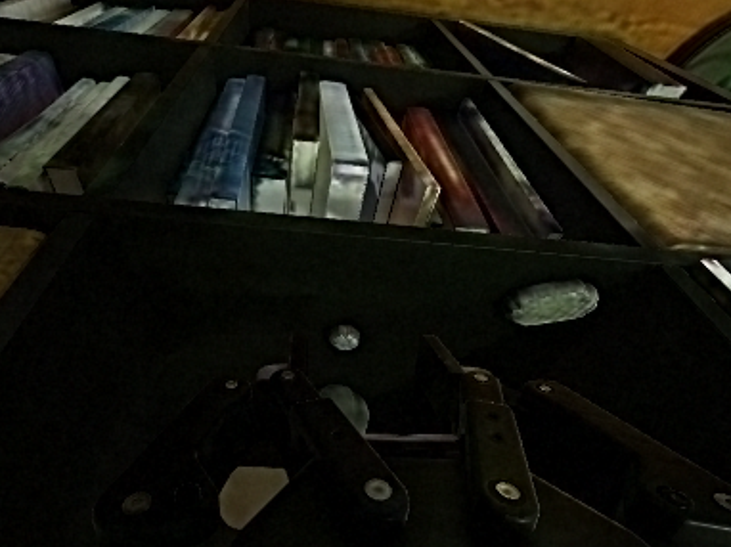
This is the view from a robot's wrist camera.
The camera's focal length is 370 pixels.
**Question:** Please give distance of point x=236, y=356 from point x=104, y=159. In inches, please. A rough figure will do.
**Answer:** 9 inches

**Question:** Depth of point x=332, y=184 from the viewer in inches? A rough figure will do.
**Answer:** 14 inches

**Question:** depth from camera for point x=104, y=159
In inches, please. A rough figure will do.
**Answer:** 13 inches

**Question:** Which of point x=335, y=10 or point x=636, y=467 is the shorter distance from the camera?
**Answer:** Point x=636, y=467

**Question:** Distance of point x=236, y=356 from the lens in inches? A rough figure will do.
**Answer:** 11 inches

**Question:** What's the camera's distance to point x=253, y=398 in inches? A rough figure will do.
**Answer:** 4 inches

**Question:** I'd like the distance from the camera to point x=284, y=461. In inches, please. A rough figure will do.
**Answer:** 4 inches

